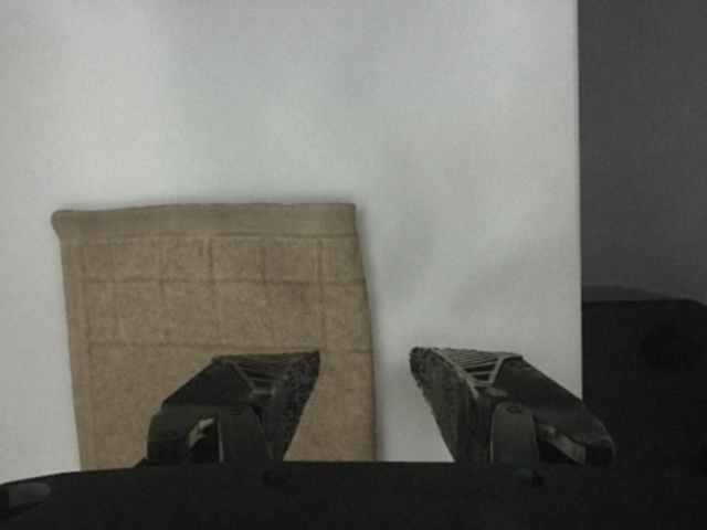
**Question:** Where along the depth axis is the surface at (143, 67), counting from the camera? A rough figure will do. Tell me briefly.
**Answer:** Approximately 20 cm.

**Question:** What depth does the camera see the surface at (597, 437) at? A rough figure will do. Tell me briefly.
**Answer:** It's roughly 7 cm from the lens.

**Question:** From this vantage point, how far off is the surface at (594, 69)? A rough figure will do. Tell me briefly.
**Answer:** Depth: 87 cm.

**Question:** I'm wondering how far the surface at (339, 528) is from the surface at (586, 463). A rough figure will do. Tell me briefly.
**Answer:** Approximately 6 cm.

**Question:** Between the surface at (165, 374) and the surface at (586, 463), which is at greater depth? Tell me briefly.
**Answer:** The surface at (165, 374) is the farther one.

